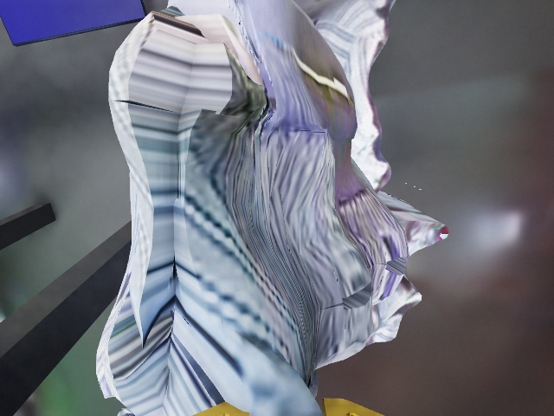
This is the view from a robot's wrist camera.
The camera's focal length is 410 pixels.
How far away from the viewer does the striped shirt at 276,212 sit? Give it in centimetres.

Approximately 11.7 centimetres.

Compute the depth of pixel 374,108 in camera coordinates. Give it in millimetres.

Approximately 395 millimetres.

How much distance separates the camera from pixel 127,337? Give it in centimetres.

Approximately 10.0 centimetres.

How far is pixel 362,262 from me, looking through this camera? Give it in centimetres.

Approximately 13.0 centimetres.

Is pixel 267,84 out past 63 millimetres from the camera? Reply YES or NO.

YES.

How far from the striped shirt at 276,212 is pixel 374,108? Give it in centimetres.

Approximately 30.9 centimetres.

